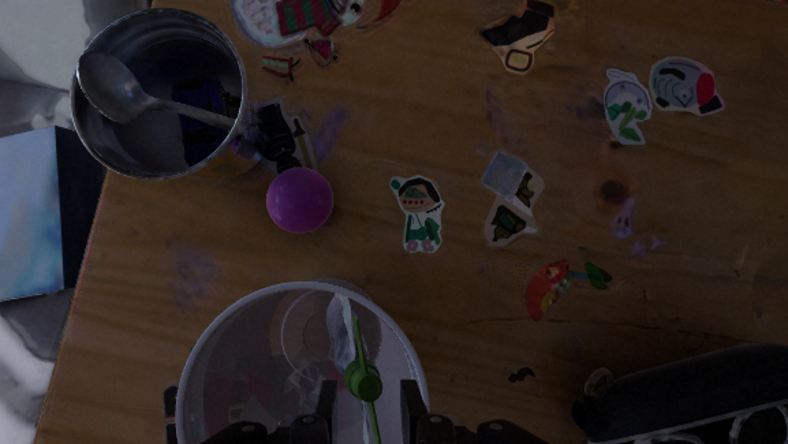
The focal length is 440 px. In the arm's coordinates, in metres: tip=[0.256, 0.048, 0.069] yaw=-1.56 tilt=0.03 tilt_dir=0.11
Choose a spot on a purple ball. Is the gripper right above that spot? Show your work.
Purple ball: at (306, 197)
Where the gripper would land: (369, 384)
Offset right in the image ≈ -0.042 m
Offset up in the image ≈ 0.094 m
Image right, in the arm's axes = (cos(yaw), sin(yaw)) = (cos(-1.56), sin(-1.56)) = (0.011, -1.000)
Image up, in the arm's axes = (-sin(yaw), cos(yaw)) = (1.000, 0.011)
Move = offset right * image right + offset up * image up = -0.042 * (0.011, -1.000) + 0.094 * (1.000, 0.011) = (0.094, 0.043) m
Target = tip + move = (0.256, 0.048) + (0.094, 0.043) = (0.350, 0.091) m
Distance to move = sqrt(0.094^2 + 0.043^2) = 0.103 m
Lined up (within 0.02 m)? 0.103 >= 0.02, so no
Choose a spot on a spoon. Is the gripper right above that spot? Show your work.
Spoon: at (119, 88)
Where the gripper would land: (369, 384)
Offset right in the image ≈ -0.135 m
Offset up in the image ≈ 0.149 m
Image right, in the arm's axes = (cos(yaw), sin(yaw)) = (cos(-1.56), sin(-1.56)) = (0.011, -1.000)
Image up, in the arm's axes = (-sin(yaw), cos(yaw)) = (1.000, 0.011)
Move = offset right * image right + offset up * image up = -0.135 * (0.011, -1.000) + 0.149 * (1.000, 0.011) = (0.148, 0.137) m
Target = tip + move = (0.256, 0.048) + (0.148, 0.137) = (0.404, 0.185) m
Distance to move = sqrt(0.148^2 + 0.137^2) = 0.202 m
Lined up (within 0.02 m)? 0.202 >= 0.02, so no
